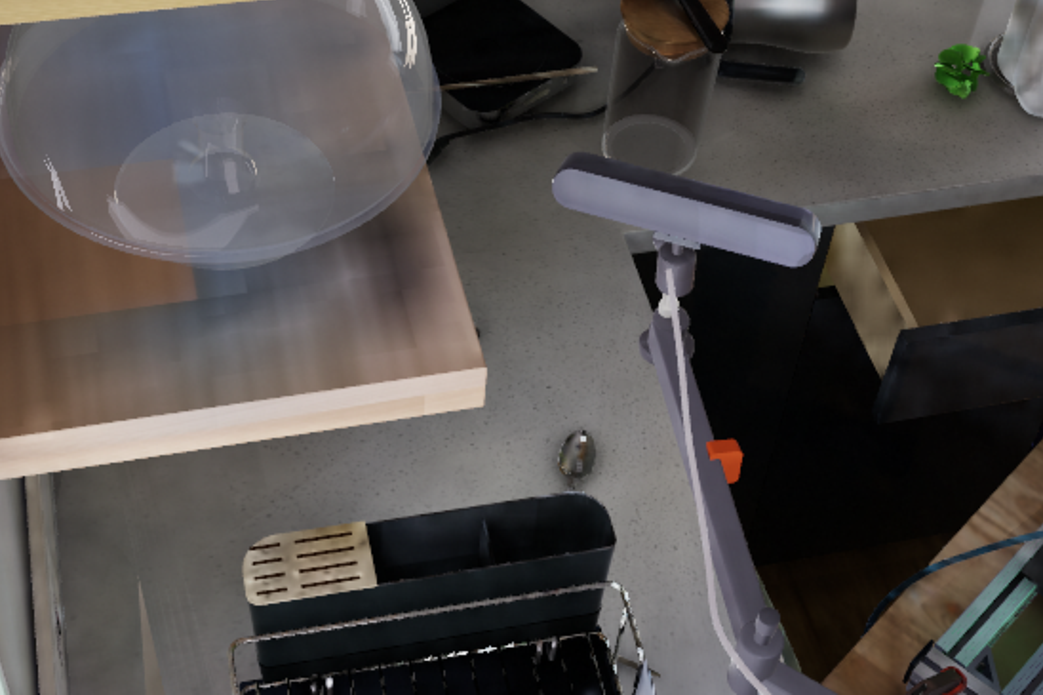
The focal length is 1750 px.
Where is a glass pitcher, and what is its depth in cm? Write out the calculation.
Pixel: (670, 126)
Edge pixels: (609, 88), (707, 112)
Size in the image = √((707 - 609)² + (112 - 88)²) = 101 px
Actual size ≈ 10.9 cm
Distance from the camera = focal length · actual size / size in the image = 1750 · 10.9 / 101 = 188.9 cm
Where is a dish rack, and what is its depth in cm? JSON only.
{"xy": [452, 665], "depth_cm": 147.0}
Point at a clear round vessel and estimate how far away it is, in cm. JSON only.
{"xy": [6, 143], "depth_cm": 106.6}
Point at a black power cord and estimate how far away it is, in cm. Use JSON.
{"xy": [444, 139], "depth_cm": 194.1}
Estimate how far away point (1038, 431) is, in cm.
244.5
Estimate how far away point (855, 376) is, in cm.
223.7
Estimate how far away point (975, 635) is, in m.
1.734
